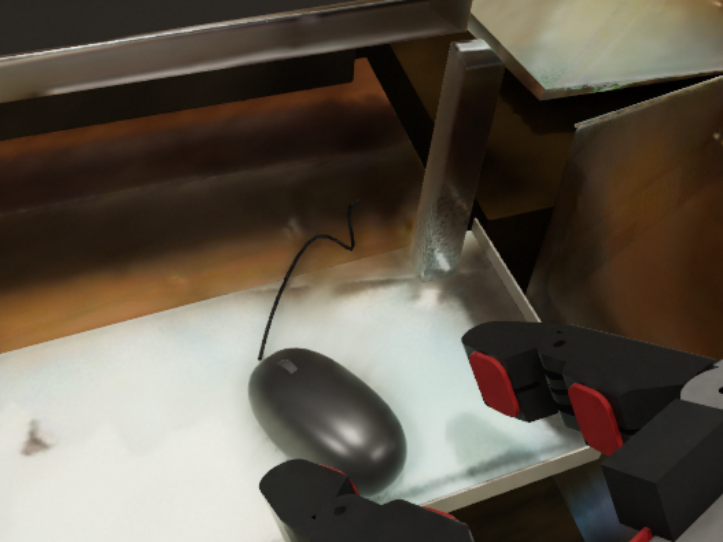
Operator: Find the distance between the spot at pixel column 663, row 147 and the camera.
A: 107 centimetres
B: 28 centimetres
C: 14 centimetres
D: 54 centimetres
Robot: D
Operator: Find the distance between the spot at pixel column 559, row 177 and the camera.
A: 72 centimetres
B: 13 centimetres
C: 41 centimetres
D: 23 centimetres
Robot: A
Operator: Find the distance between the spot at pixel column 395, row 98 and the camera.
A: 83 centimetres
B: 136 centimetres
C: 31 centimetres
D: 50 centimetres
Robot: A
